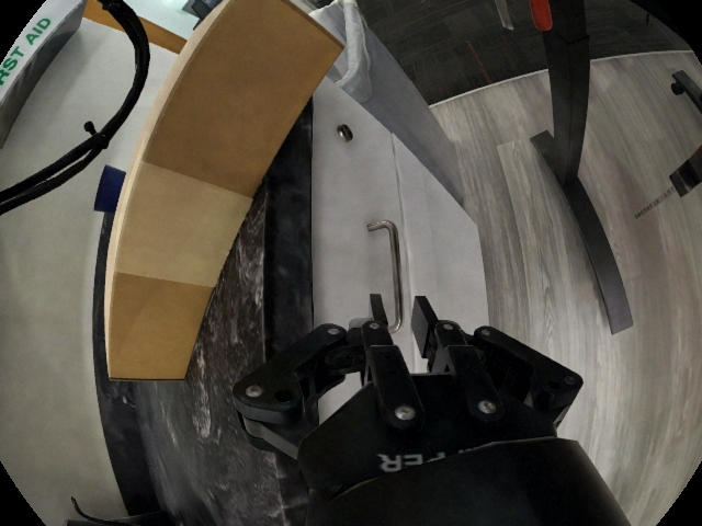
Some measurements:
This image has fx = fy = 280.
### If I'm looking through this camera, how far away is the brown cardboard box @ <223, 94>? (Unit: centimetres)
12.2 cm

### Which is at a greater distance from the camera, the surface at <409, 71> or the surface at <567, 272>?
the surface at <409, 71>

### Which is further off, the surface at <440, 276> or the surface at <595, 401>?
the surface at <595, 401>

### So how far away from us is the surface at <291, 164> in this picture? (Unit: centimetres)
18.7 cm

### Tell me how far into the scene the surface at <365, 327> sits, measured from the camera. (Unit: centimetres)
12.2 cm

